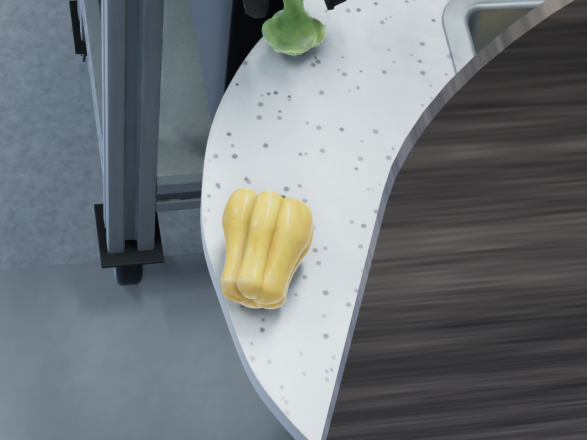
Operator: In the actual world, the surface at <62, 247> is how far from the yellow bell pepper at <275, 250>? Use cm.
Robot: I'd say 72.3 centimetres.
Operator: Which of these two is further from the camera: the surface at <73, 15>, the yellow bell pepper at <275, 250>?
Robot: It would be the surface at <73, 15>.
Operator: Along the viewing direction, how far away is the green broccoli at <297, 38>? Use cm.
Robot: Depth: 90.1 centimetres.
Operator: Camera-to-surface at <49, 282> range? Use cm.
Robot: It's 146.4 centimetres away.
